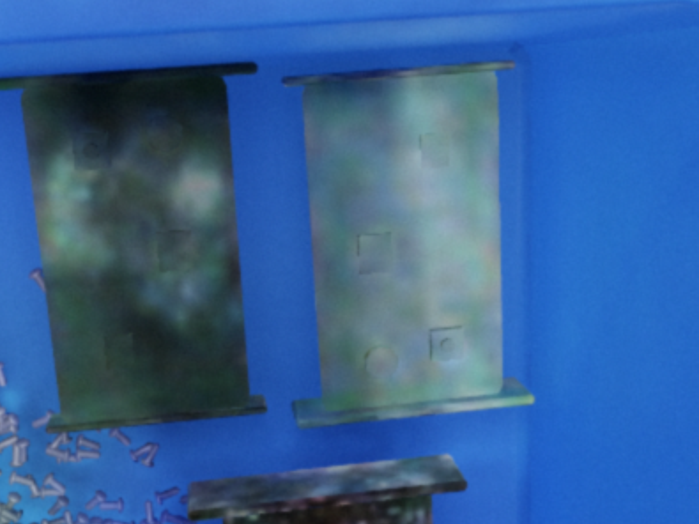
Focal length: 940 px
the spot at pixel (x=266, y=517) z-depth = 151mm
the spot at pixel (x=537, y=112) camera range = 173mm
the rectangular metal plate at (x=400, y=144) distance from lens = 166mm
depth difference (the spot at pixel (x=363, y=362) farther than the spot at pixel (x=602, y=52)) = 28mm
